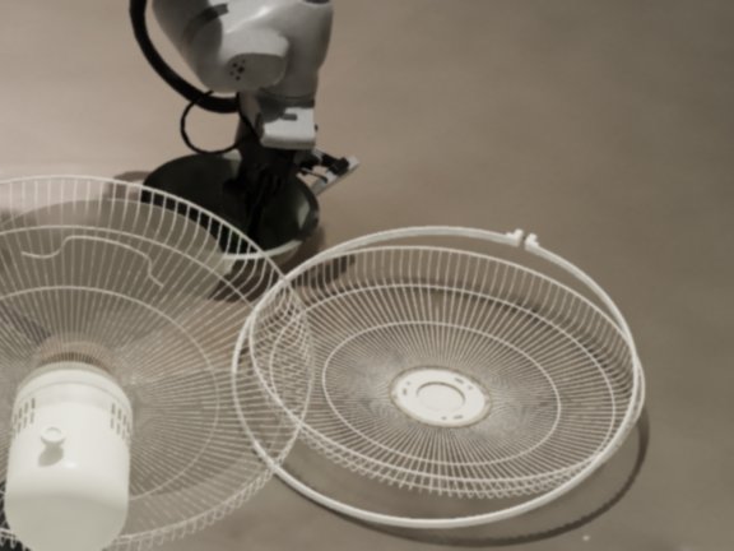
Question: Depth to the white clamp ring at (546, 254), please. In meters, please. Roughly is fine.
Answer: 3.7

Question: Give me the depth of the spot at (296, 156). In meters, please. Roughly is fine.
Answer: 3.7

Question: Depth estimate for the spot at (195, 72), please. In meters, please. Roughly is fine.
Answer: 3.6

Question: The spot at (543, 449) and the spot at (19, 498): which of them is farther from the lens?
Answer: spot at (543, 449)

